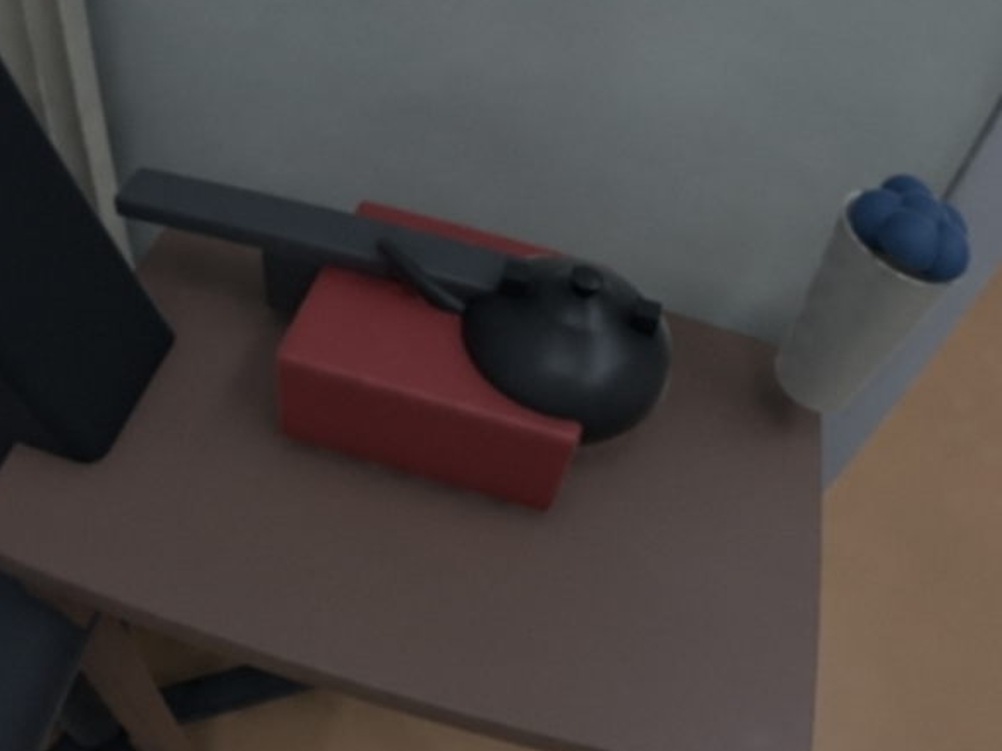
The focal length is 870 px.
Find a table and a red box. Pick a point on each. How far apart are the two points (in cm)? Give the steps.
Table: pixel (710, 643), depth ≈ 39.6 cm
Red box: pixel (366, 396), depth ≈ 38.4 cm
Difference across the image ≈ 19.8 cm
Depth difference = 39.6 - 38.4 = 1.2 cm
Distance = sqrt(difference across the image^2 + depth difference^2) = sqrt(19.8^2 + 1.2^2) = 19.8 cm
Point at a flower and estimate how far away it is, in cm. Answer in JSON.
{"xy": [923, 238], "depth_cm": 34.1}
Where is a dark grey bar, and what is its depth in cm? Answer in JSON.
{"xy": [239, 210], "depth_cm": 41.2}
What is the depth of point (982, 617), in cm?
110.5
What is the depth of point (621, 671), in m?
0.382
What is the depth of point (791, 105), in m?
0.418
